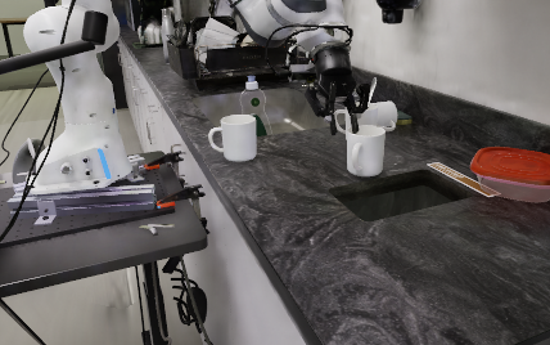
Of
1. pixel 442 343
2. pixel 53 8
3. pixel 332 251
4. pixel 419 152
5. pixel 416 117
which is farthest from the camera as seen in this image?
pixel 416 117

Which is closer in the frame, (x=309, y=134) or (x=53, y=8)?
(x=53, y=8)

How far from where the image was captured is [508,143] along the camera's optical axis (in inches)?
37.84

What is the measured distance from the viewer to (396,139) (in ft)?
3.715

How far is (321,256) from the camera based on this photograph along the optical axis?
2.199 feet

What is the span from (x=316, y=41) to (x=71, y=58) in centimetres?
49.3

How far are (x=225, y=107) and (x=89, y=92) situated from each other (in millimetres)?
710

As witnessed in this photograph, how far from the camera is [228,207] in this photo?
34.33 inches

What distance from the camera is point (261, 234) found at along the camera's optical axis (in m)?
0.734

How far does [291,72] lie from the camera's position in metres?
1.003

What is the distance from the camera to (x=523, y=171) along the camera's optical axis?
80.2cm

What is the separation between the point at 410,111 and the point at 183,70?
84.6 cm

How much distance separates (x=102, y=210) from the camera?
1.063m

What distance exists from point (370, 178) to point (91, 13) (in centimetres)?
59.3

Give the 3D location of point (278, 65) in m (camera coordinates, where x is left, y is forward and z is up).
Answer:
(-0.013, 1.772, 0.418)

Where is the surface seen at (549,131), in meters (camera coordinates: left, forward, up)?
(-0.534, 0.860, 0.078)

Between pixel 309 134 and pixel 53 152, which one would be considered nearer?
pixel 53 152
